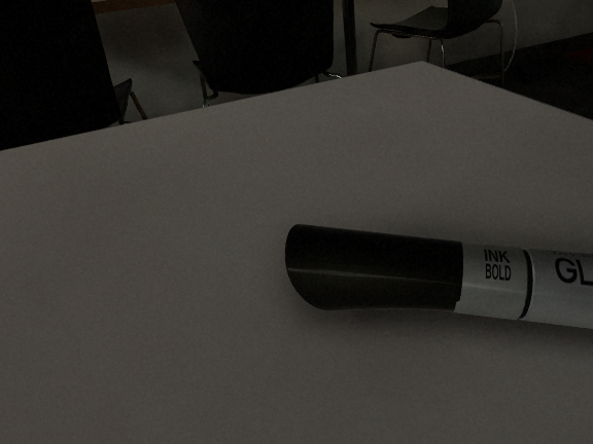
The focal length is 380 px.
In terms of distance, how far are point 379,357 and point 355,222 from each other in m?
0.052

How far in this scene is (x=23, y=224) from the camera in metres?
0.156

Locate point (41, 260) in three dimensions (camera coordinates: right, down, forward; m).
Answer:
(-0.085, 0.013, 0.134)

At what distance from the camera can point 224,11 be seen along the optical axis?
3.452 feet

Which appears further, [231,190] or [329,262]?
[231,190]

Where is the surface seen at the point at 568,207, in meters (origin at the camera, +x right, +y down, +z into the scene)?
(0.089, -0.005, 0.116)

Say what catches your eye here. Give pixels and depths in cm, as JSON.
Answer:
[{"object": "marker", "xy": [587, 295], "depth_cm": 7.1}, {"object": "chair", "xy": [447, 26], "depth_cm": 143.3}]

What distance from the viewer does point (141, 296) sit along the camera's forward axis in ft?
0.369

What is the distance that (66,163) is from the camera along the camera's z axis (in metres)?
0.200

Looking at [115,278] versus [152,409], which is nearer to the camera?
[152,409]

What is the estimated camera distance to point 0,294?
0.123 meters

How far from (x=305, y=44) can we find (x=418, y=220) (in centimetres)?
116.9

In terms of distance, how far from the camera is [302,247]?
0.087 metres

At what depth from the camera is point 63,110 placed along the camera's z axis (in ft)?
3.317

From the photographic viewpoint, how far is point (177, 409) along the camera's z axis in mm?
82

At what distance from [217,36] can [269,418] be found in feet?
3.870

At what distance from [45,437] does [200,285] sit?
0.047 meters

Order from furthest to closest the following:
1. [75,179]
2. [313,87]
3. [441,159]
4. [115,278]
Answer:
[313,87] > [75,179] > [441,159] > [115,278]
